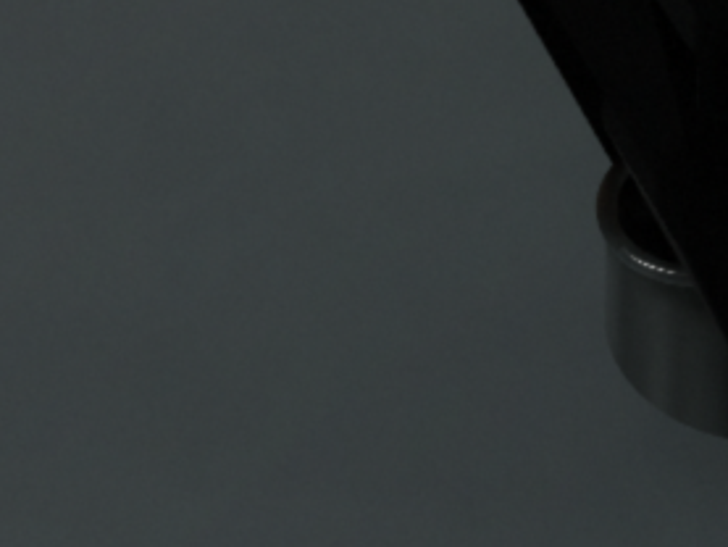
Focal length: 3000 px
**What's the camera depth reading for the surface at (624, 203)?
a. 15.7 inches
b. 26.2 inches**
a.

**What's the camera's distance to the surface at (676, 156)?
a. 12.6 inches
b. 3.0 inches
c. 26.1 inches
d. 6.1 inches**
a.

**I want to know how far the surface at (624, 180) is from the camera.
a. 153.7 inches
b. 33.4 inches
c. 15.6 inches
d. 71.6 inches**
c.

